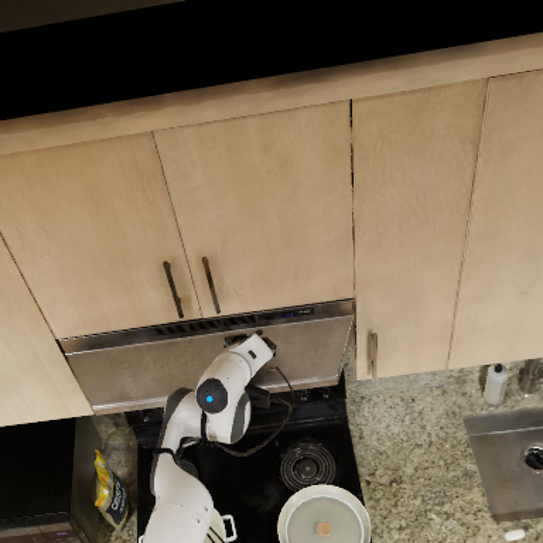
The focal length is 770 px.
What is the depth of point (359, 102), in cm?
145.5
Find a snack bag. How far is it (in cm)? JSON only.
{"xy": [103, 482], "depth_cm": 247.6}
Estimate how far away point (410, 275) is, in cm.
184.5
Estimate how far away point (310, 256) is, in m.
1.78
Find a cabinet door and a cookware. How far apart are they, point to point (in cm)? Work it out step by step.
Cabinet door: at (53, 202), depth ≈ 161.6 cm
Cookware: at (352, 501), depth ≈ 246.2 cm
Gap in the image plane ≈ 119.0 cm
Depth gap = 246.2 − 161.6 = 84.6 cm
Distance = √(gap in the image plane² + depth gap²) = √(119.0² + 84.6²) = 146.0 cm
